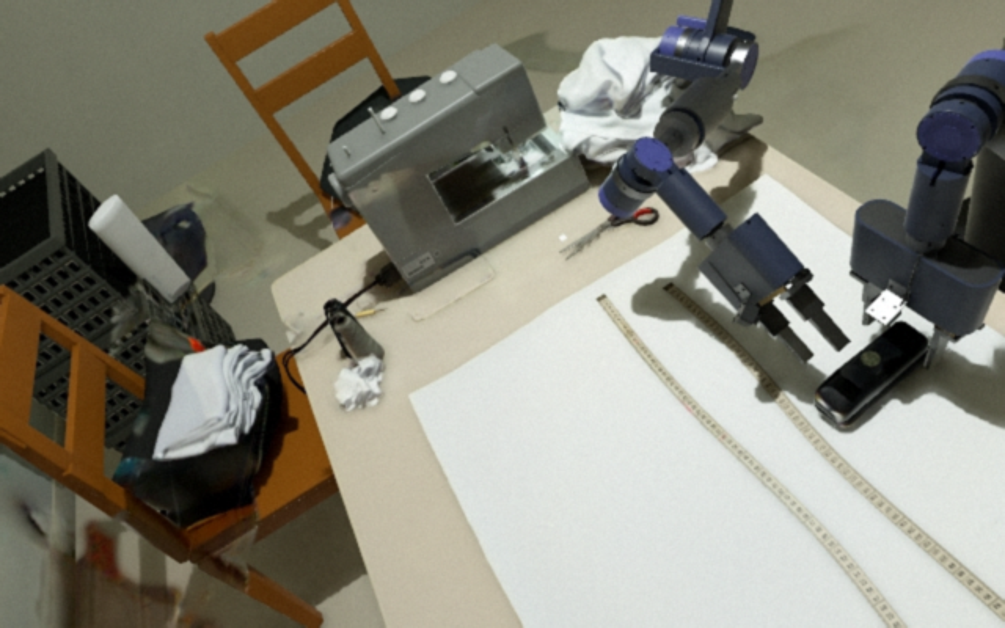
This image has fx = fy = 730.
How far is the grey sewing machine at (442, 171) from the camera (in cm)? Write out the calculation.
Real size ≈ 34.5 cm
Endpoints: (364, 218), (542, 113)
Size in the image = √((542 − 364)² + (218 − 113)²) = 207 px
Depth = focal length × real size / size in the image = 730 × 34.5 / 207 = 121.7 cm
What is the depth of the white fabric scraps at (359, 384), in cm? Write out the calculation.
Real size ≈ 8.4 cm
Endpoints: (332, 389), (381, 381)
Size in the image = √((381 − 332)² + (389 − 381)²) = 50 px
Depth = focal length × real size / size in the image = 730 × 8.4 / 50 = 122.6 cm
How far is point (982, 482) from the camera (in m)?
0.805
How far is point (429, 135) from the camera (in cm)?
116.2
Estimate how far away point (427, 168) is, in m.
1.196
